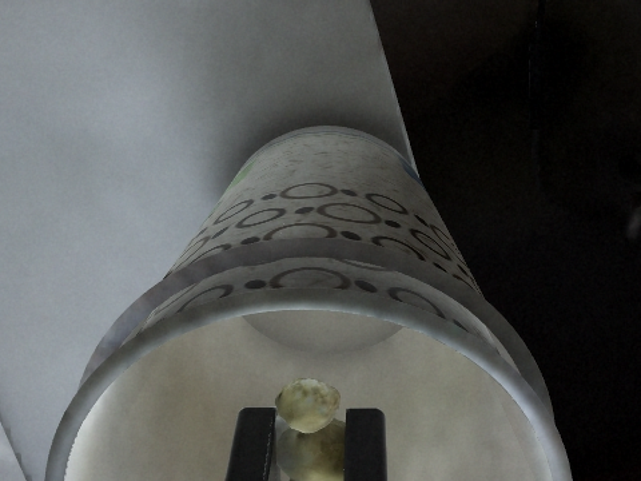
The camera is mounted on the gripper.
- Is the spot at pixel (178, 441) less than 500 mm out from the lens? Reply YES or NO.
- YES.
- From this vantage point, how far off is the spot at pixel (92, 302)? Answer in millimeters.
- Approximately 304 mm.
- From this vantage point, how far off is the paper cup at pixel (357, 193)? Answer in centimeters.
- Approximately 21.3 cm.
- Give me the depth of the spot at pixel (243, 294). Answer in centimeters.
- Approximately 15.6 cm.
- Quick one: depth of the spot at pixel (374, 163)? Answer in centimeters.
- Approximately 24.5 cm.
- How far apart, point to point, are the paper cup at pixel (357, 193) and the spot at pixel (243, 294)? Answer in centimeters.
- Approximately 6.2 cm.
